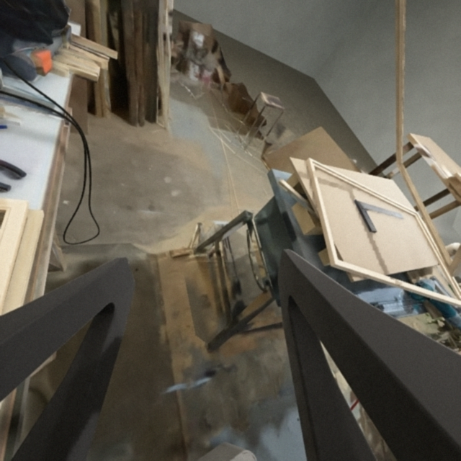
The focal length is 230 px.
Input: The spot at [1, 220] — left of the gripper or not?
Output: Yes.
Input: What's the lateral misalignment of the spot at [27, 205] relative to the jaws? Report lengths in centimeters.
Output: 31.8 left
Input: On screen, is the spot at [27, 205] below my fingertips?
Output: No.
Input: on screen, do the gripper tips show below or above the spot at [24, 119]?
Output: Below.
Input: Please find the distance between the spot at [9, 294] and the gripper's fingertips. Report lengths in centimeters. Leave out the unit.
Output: 38.0
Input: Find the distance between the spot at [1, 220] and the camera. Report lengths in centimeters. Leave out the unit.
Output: 36.3
